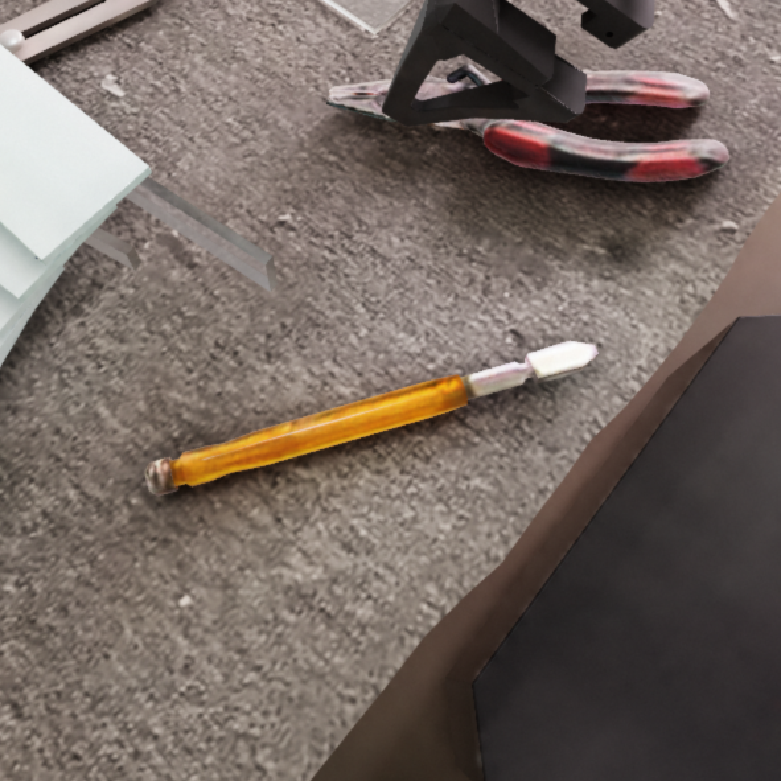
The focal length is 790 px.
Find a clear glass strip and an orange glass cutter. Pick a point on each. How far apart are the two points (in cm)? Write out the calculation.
Clear glass strip: at (185, 223), depth ≈ 34.3 cm
Orange glass cutter: at (305, 438), depth ≈ 30.3 cm
Difference across the image ≈ 10.0 cm
Depth difference = 34.3 − 30.3 = 4.0 cm
Total distance = √(difference across the image² + depth difference²) = √(10.0² + 4.0²) = 10.8 cm
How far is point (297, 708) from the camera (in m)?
0.28
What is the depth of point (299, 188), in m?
0.37
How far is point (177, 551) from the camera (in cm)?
30.0
